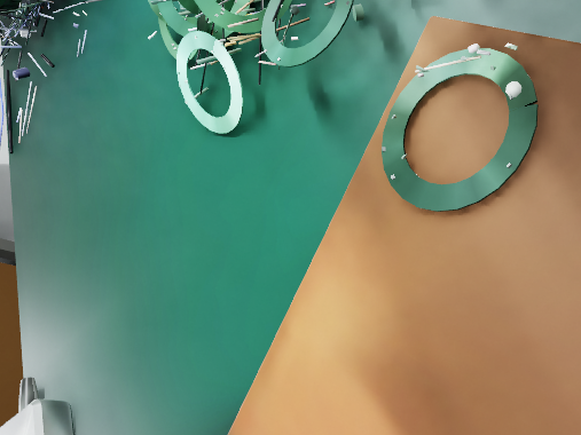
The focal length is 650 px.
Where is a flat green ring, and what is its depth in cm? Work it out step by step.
Position in the image: (398, 116)
Endpoints: (415, 205), (504, 53)
Apparent size = sqrt((504 - 415)^2 + (205 - 53)^2) = 176 px
Actual size: about 6.7 cm
Depth = focal length * actual size / apparent size = 650 * 6.7 / 176 = 24.7 cm
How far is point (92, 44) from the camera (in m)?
0.595
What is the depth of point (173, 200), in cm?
46.4
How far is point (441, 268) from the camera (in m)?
0.245
